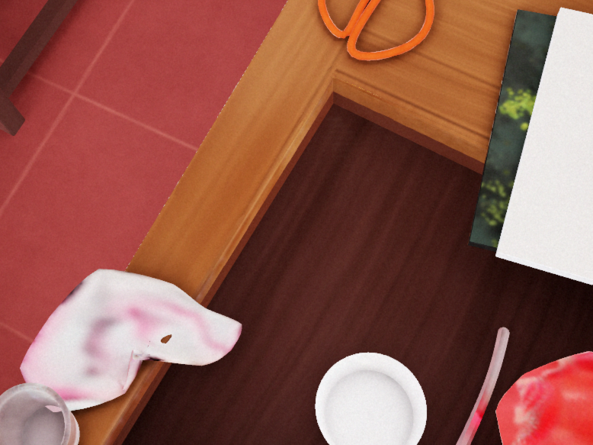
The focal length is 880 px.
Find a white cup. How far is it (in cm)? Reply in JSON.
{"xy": [355, 406], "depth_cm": 65.2}
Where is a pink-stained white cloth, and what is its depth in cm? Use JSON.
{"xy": [90, 354], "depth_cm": 64.0}
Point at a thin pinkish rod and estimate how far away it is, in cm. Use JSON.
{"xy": [479, 410], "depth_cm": 63.6}
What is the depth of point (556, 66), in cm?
66.4
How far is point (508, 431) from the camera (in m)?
0.56
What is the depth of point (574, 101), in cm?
65.2
